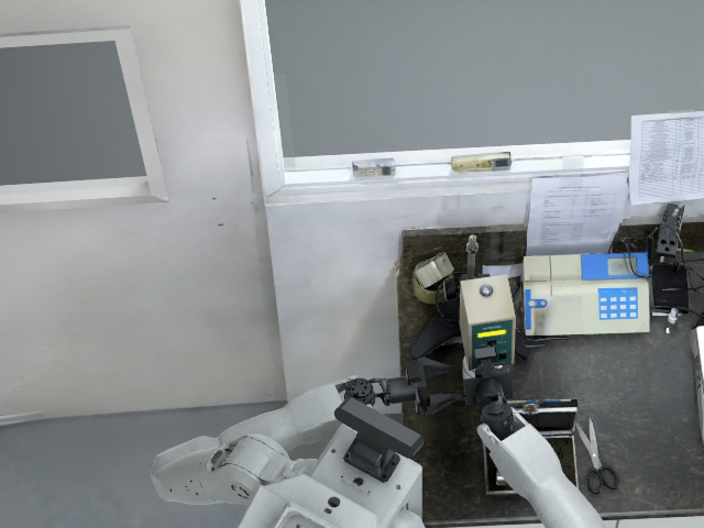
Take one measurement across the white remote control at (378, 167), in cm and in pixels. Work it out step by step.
Physical size ≈ 9.4 cm
Edges: (352, 169), (394, 166)
Size in pixels = √((394 − 352)² + (169 − 166)²) = 42 px
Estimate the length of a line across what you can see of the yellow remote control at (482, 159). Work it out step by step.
Physical size ≈ 13.6 cm
Edges: (451, 162), (512, 158)
Size in pixels = √((512 − 451)² + (162 − 158)²) = 61 px
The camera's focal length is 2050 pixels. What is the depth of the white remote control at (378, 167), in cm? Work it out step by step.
Distance from the camera = focal length × physical size / size in pixels = 2050 × 9.4 / 42 = 458.8 cm
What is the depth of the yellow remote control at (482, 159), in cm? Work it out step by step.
Distance from the camera = focal length × physical size / size in pixels = 2050 × 13.6 / 61 = 457.0 cm
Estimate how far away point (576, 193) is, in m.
4.593
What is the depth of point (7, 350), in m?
5.272
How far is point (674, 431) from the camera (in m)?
4.641
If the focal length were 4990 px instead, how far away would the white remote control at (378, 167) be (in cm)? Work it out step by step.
Distance from the camera = focal length × physical size / size in pixels = 4990 × 9.4 / 42 = 1116.8 cm
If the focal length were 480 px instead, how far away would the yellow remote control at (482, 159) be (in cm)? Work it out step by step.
Distance from the camera = focal length × physical size / size in pixels = 480 × 13.6 / 61 = 107.0 cm
